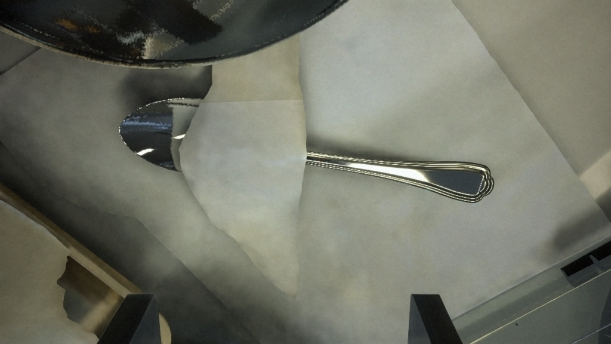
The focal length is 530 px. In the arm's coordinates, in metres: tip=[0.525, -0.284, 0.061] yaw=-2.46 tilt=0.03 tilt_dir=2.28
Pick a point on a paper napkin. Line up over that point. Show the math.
Paper napkin: pixel (249, 96)
Where the gripper would land: (293, 188)
Gap right in the picture ≈ -0.019 m
Gap up in the picture ≈ 0.044 m
Picture right, in the arm's axes = (cos(yaw), sin(yaw)) = (cos(-2.46), sin(-2.46)) = (-0.777, -0.630)
Picture up, in the arm's axes = (-sin(yaw), cos(yaw)) = (0.630, -0.777)
Move = gap right × picture right + gap up × picture up = -0.019 × (-0.777, -0.630) + 0.044 × (0.630, -0.777) = (0.042, -0.022) m
New position = tip + move = (0.525, -0.284) + (0.042, -0.022) = (0.567, -0.306) m
Distance to move = √(0.042² + (-0.022)²) = 0.047 m
Lined up to begin with (within 0.02 m)? 0.047 ≥ 0.02, so no
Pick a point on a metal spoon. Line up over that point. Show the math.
Metal spoon: pixel (457, 186)
Where the gripper would land: (293, 188)
Gap right in the picture ≈ 0.078 m
Gap up in the picture ≈ -0.001 m
Picture right, in the arm's axes = (cos(yaw), sin(yaw)) = (cos(-2.46), sin(-2.46)) = (-0.777, -0.630)
Picture up, in the arm's axes = (-sin(yaw), cos(yaw)) = (0.630, -0.777)
Move = gap right × picture right + gap up × picture up = 0.078 × (-0.777, -0.630) + (-0.001) × (0.630, -0.777) = (-0.061, -0.048) m
New position = tip + move = (0.525, -0.284) + (-0.061, -0.048) = (0.464, -0.332) m
Distance to move = √((-0.061)² + (-0.048)²) = 0.078 m
Lined up to begin with (within 0.02 m)? 0.078 ≥ 0.02, so no
